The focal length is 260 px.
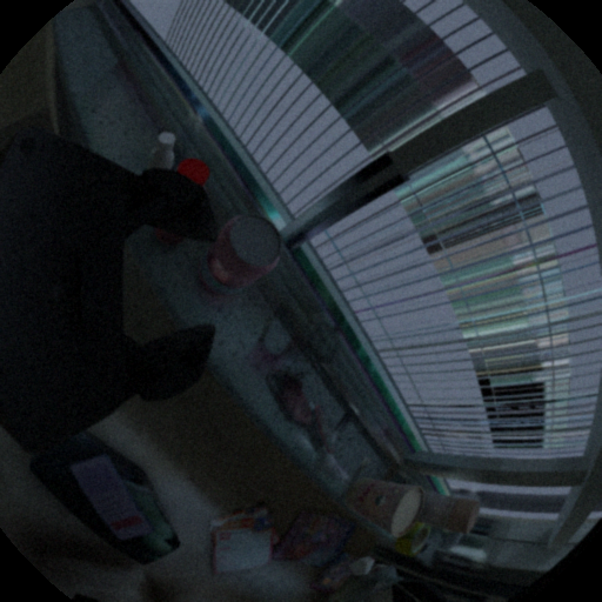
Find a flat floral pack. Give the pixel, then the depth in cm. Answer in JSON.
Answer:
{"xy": [340, 567], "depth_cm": 48.1}

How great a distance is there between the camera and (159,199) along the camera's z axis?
10.2cm

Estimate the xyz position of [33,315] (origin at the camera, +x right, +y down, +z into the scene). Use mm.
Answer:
(-61, 3, 37)

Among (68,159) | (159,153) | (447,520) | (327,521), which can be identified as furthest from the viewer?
(327,521)

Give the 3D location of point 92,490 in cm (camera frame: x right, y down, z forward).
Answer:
(-31.8, 28.9, 22.6)

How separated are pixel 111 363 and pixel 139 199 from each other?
0.083 m

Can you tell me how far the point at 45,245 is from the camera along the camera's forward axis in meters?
0.039

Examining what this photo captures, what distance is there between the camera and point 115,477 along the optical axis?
0.834ft

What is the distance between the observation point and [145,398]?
0.097 metres

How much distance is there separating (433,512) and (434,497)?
2.9cm

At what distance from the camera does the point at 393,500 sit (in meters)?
0.289

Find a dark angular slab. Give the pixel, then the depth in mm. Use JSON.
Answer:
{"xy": [142, 548], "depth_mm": 236}

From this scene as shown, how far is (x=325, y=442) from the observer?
1.136ft

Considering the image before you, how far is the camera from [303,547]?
17.51 inches

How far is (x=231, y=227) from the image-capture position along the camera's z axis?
0.230 m

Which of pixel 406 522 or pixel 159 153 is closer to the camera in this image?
pixel 159 153

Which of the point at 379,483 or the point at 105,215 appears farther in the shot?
the point at 379,483

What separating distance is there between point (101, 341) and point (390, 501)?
0.415 metres

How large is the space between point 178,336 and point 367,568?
53.2cm
